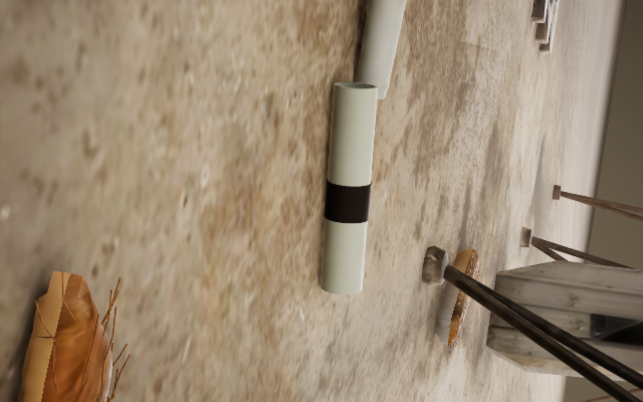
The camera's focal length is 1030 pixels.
which nearer the surface at column 46, row 322 vs the brown chair at pixel column 491, row 298 ... The surface at column 46, row 322.
lens-to-short grey tube at pixel column 363, row 99 distance ... 0.409m.
the short grey tube at pixel column 363, row 99 to the brown chair at pixel column 491, row 298 straight line ... 0.281m.
less depth (the surface at column 362, row 237 vs the surface at column 66, row 276) ... The surface at column 66, row 276.
the surface at column 326, row 192 to the surface at column 57, row 366 depth separation ... 0.209m.
